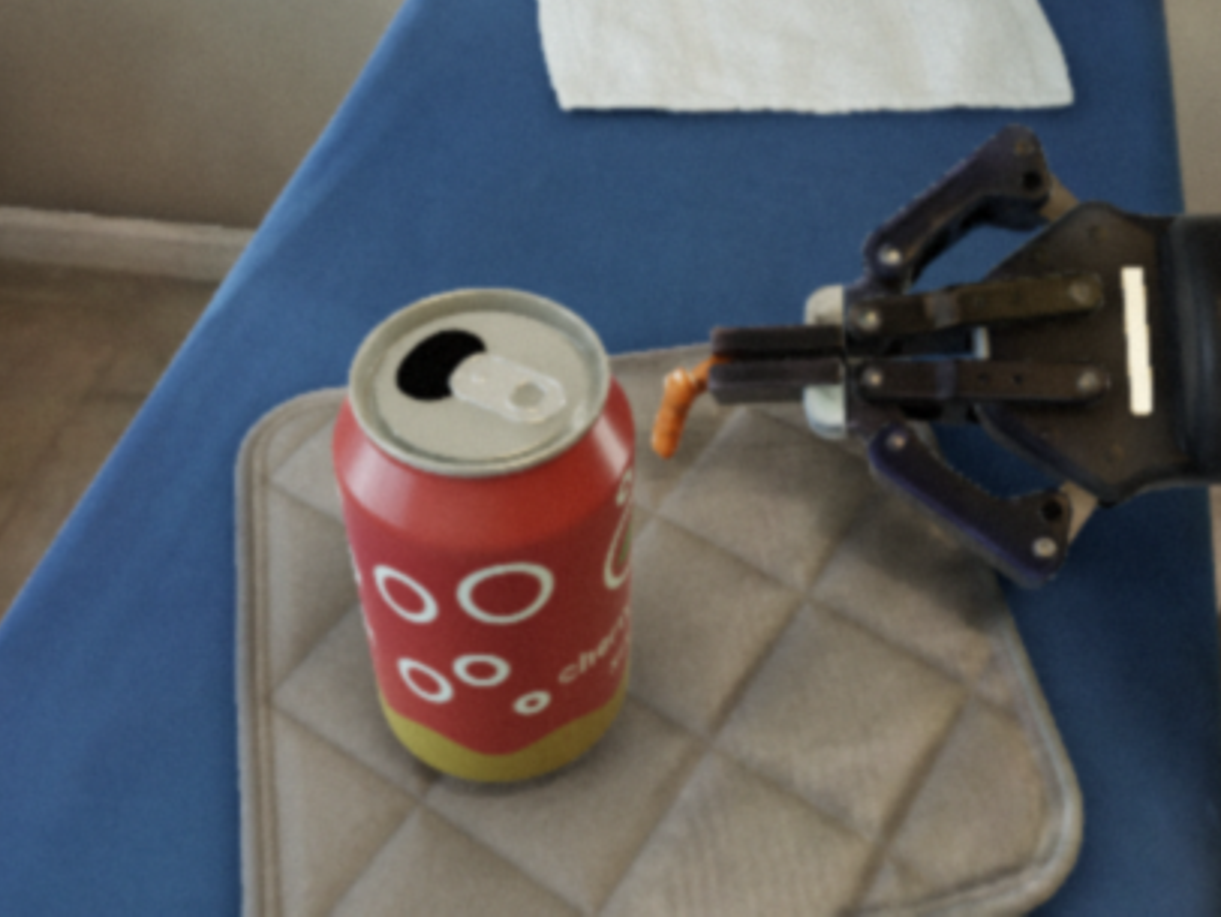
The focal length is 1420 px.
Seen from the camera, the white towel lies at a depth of 64.4 centimeters.
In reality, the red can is 6.2 centimeters wide.
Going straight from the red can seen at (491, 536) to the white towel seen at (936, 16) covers 43.5 centimeters.
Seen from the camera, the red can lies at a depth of 28.2 centimeters.
